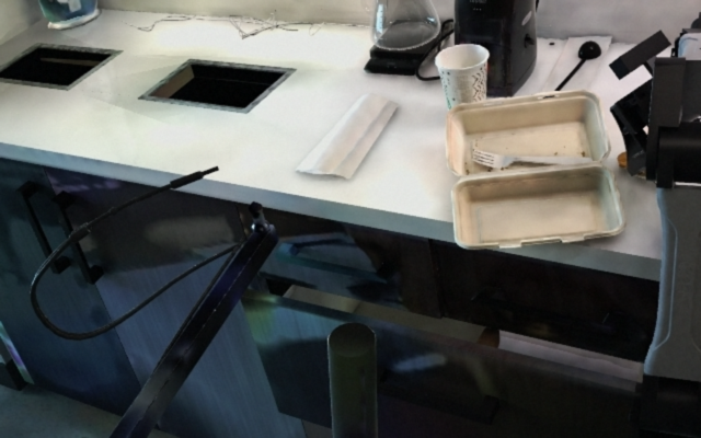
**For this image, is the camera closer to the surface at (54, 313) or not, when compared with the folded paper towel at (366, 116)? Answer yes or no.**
No.

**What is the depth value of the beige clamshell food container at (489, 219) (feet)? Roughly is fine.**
The beige clamshell food container at (489, 219) sits about 4 feet away.

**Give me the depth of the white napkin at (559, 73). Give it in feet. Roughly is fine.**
Its depth is about 5 feet.

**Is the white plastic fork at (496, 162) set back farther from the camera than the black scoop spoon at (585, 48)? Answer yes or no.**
No.

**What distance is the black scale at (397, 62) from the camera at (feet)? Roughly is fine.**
Looks like 6 feet.

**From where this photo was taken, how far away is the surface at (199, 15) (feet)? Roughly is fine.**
Around 7 feet.

